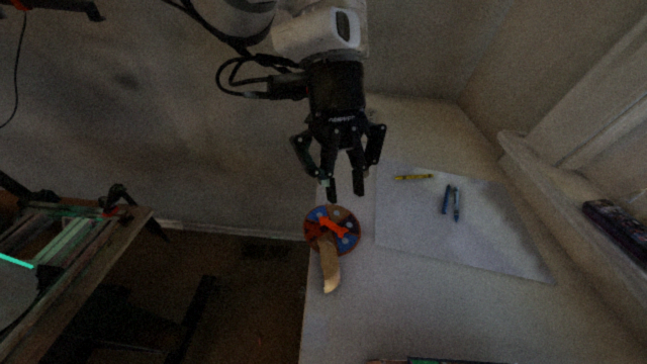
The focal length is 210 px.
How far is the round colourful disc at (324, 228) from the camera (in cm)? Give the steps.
True size ≈ 9.6 cm
Edge pixels: (303, 225), (360, 234)
Size in the image = sqrt((360 - 303)^2 + (234 - 225)^2) = 58 px
Distance = focal length * true size / size in the image = 210 * 9.6 / 58 = 34.8 cm
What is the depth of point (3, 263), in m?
0.415
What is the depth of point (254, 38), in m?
0.283
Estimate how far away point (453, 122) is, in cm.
63.8
